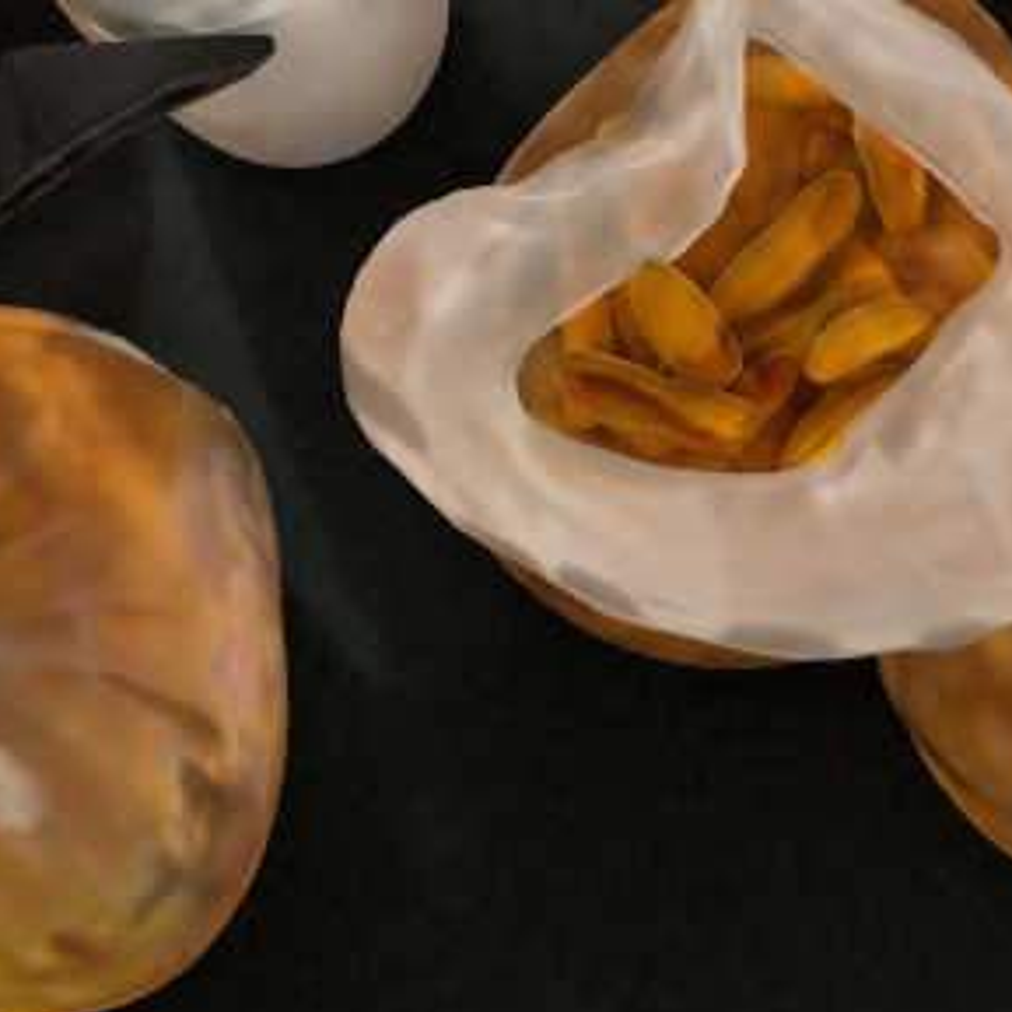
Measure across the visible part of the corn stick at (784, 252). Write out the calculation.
Real size ≈ 4.3 cm
Edges: (721, 316), (857, 180)
Apparent size = √((857 - 721)² + (316 - 180)²) = 192 px
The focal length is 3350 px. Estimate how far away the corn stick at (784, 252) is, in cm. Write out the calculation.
Depth = focal length · real size / apparent size = 3350 · 4.3 / 192 = 75.0 cm
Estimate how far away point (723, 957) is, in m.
0.831
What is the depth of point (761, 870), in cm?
83.2
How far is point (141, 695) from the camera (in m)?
0.734
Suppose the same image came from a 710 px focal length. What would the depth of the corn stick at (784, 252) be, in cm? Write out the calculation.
Depth = focal length · real size / apparent size = 710 · 4.3 / 192 = 15.9 cm
